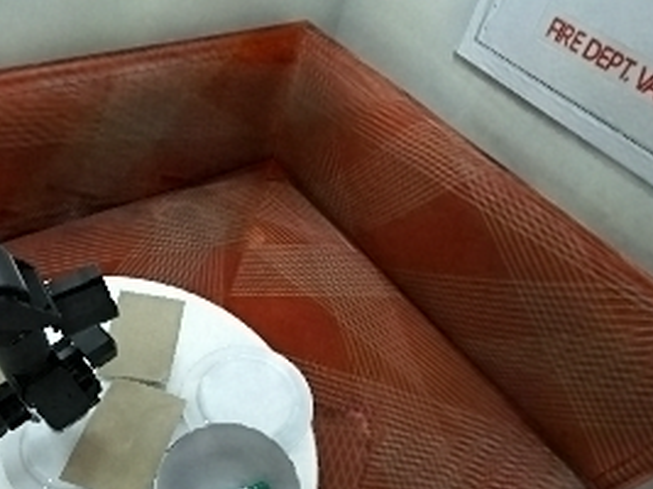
* **depth to the spot at pixel (x=524, y=377):** 46.5 inches.
* **front-most of the grey bowl located at (x=231, y=460), the spot at pixel (x=370, y=86):** The grey bowl located at (x=231, y=460).
* **the spot at pixel (x=407, y=460) depth estimate:** 41.2 inches.
* **the grey bowl located at (x=231, y=460) → the spot at pixel (x=25, y=231) length:** 34.6 inches.
* **the spot at pixel (x=25, y=231) depth (from camera):** 49.0 inches.
* **further back: the spot at pixel (x=309, y=343) or the spot at pixel (x=238, y=485):** The spot at pixel (x=309, y=343).
* **the spot at pixel (x=421, y=52) camera range:** 60.8 inches.
